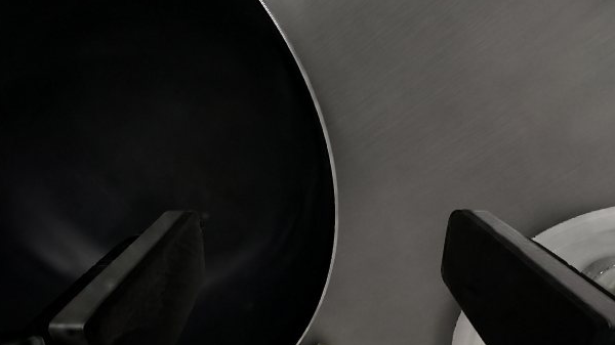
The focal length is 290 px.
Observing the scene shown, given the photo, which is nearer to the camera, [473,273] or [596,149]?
[473,273]

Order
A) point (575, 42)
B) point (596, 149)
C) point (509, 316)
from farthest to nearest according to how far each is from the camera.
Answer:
point (596, 149) → point (575, 42) → point (509, 316)

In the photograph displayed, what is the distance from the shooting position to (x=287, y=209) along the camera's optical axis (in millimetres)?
214

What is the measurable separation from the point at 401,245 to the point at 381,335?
9.4 centimetres

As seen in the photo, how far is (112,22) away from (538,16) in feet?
0.87

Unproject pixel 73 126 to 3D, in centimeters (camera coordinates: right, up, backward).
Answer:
(-16.4, 3.2, -19.9)

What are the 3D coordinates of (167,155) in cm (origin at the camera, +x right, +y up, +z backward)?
(-10.1, 1.2, -20.5)

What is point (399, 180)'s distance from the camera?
213 millimetres

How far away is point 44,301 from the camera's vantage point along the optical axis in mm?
194

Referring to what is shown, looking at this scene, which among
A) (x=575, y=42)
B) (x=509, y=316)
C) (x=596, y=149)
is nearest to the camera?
(x=509, y=316)

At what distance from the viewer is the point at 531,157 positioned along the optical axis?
207 millimetres

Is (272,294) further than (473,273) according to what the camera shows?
Yes

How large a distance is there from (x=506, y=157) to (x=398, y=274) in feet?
0.40

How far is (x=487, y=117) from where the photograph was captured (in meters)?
0.20

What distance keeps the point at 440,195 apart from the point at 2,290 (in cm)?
30.7

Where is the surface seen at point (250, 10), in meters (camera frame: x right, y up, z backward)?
(-0.030, 0.085, -0.152)

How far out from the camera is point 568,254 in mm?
228

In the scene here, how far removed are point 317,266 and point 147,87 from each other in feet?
0.53

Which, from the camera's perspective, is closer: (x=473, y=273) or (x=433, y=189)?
(x=473, y=273)

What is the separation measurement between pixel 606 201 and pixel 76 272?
407mm

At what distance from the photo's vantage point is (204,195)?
214mm

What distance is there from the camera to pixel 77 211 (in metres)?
0.22

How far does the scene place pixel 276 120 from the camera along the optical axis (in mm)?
198
